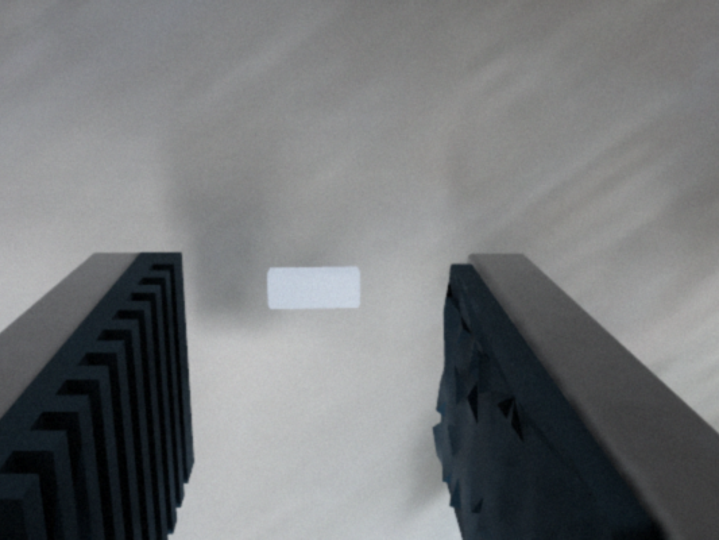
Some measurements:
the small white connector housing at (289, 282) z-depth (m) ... 0.091
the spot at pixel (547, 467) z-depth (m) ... 0.040
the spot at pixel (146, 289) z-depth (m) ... 0.059
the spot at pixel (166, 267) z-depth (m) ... 0.066
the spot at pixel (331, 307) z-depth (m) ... 0.092
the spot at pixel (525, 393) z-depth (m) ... 0.046
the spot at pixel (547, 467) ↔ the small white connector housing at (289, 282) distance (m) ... 0.055
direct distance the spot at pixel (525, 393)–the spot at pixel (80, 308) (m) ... 0.034
